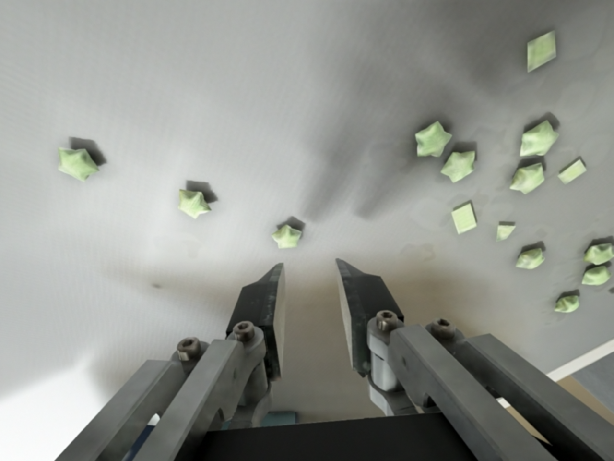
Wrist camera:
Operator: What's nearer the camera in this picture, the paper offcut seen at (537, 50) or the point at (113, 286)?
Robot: The paper offcut seen at (537, 50) sits closer.
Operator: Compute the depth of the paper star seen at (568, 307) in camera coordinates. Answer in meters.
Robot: Somewhere near 0.190 meters.
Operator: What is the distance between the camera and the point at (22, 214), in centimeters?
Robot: Roughly 14.1 centimeters.
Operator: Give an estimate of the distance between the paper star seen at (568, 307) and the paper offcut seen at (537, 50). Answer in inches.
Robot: I'd say 6.9 inches.
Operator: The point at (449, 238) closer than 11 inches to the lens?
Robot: Yes
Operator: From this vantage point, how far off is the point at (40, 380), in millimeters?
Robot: About 235 millimeters.
